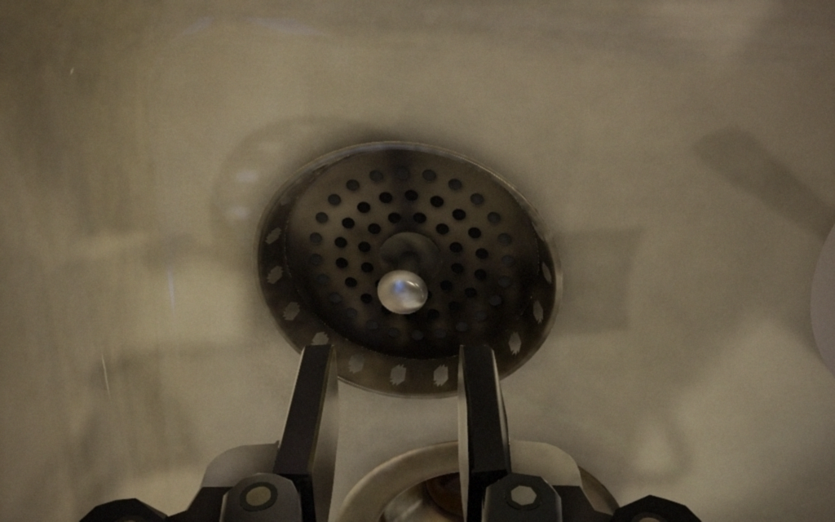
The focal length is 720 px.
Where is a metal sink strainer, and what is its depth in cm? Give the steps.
Pixel: (410, 238)
Edges: (253, 239), (560, 301)
Apparent size = sqrt((560 - 253)**2 + (301 - 239)**2) = 313 px
Actual size ~ 8.2 cm
Distance = focal length * actual size / apparent size = 720 * 8.2 / 313 = 18.9 cm
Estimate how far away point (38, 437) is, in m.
0.210
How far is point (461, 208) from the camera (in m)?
0.190
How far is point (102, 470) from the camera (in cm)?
23.8
